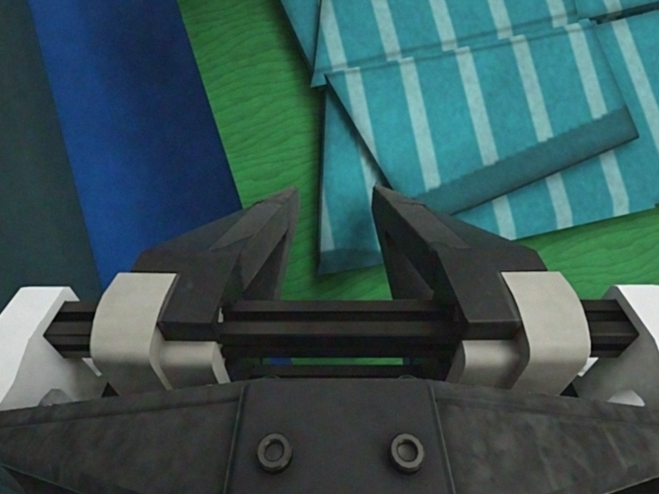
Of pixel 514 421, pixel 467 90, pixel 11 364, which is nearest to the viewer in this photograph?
pixel 514 421

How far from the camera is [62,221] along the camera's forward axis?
0.252 metres

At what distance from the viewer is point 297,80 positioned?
0.186 meters

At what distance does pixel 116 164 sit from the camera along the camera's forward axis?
28.1 cm

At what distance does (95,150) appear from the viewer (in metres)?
0.282

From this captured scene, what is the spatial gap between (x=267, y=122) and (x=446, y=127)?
83 millimetres

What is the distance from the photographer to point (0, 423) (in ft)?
0.218

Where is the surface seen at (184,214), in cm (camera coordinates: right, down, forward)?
(-10.6, -2.4, 27.6)

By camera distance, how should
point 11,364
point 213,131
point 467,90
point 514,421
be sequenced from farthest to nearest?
point 213,131, point 467,90, point 11,364, point 514,421

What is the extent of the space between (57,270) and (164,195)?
0.083 meters

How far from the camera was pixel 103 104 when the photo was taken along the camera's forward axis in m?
0.286

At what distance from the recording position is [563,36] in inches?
6.81

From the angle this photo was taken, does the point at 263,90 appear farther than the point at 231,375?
Yes

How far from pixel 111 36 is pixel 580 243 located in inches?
13.56

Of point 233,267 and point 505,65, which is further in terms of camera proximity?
point 505,65

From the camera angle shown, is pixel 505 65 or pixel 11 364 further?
pixel 505 65

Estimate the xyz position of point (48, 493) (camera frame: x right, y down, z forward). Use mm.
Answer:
(-51, 45, 69)

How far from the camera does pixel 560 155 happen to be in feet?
0.547

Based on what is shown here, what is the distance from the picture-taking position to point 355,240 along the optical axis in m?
0.168

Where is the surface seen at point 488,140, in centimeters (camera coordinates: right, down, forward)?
(7.0, -4.7, 16.8)

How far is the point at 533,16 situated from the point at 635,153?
0.255 ft

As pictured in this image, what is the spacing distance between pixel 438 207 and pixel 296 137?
0.074m

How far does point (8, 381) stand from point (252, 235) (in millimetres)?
59
